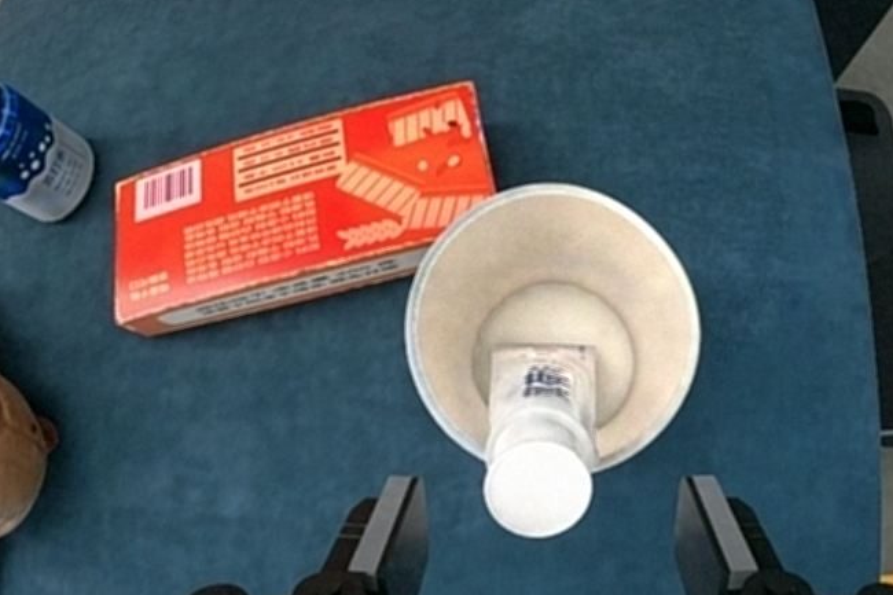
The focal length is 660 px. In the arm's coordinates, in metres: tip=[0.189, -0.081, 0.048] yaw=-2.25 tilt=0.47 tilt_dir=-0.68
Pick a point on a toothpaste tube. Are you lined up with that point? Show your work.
Toothpaste tube: pixel (515, 395)
Spot straight below the gripper: (550, 503)
Gap right in the image: about -0.011 m
Gap up in the image: about 0.035 m
Image right, in the arm's axes = (cos(yaw), sin(yaw)) = (cos(-2.25), sin(-2.25)) = (-0.628, -0.778)
Image up, in the arm's axes = (-sin(yaw), cos(yaw)) = (0.778, -0.628)
Move = gap right * image right + gap up * image up = -0.011 * (-0.628, -0.778) + 0.035 * (0.778, -0.628) = (0.034, -0.013) m
New position = tip + move = (0.189, -0.081) + (0.034, -0.013) = (0.223, -0.094) m
Length of the move = sqrt(0.034^2 + (-0.013)^2) = 0.036 m
Lined up (within 0.02 m)? 0.036 >= 0.02, so no
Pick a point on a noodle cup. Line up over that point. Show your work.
Noodle cup: pixel (613, 298)
Spot straight below the gripper: (550, 503)
Gap right in the image: about 0.033 m
Gap up in the image: about 0.094 m
Image right, in the arm's axes = (cos(yaw), sin(yaw)) = (cos(-2.25), sin(-2.25)) = (-0.628, -0.778)
Image up, in the arm's axes = (-sin(yaw), cos(yaw)) = (0.778, -0.628)
Move = gap right * image right + gap up * image up = 0.033 * (-0.628, -0.778) + 0.094 * (0.778, -0.628) = (0.052, -0.085) m
New position = tip + move = (0.189, -0.081) + (0.052, -0.085) = (0.241, -0.166) m
Length of the move = sqrt(0.052^2 + (-0.085)^2) = 0.100 m
Lined up already (within 0.02 m)? 0.100 >= 0.02, so no
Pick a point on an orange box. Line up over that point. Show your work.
Orange box: pixel (173, 257)
Spot straight below the gripper: (550, 503)
Gap right in the image: about -0.201 m
Gap up in the image: about 0.114 m
Image right, in the arm's axes = (cos(yaw), sin(yaw)) = (cos(-2.25), sin(-2.25)) = (-0.628, -0.778)
Image up, in the arm's axes = (-sin(yaw), cos(yaw)) = (0.778, -0.628)
Move = gap right * image right + gap up * image up = -0.201 * (-0.628, -0.778) + 0.114 * (0.778, -0.628) = (0.215, 0.085) m
New position = tip + move = (0.189, -0.081) + (0.215, 0.085) = (0.404, 0.004) m
Length of the move = sqrt(0.215^2 + 0.085^2) = 0.231 m
Lined up already (within 0.02 m)? 0.231 >= 0.02, so no
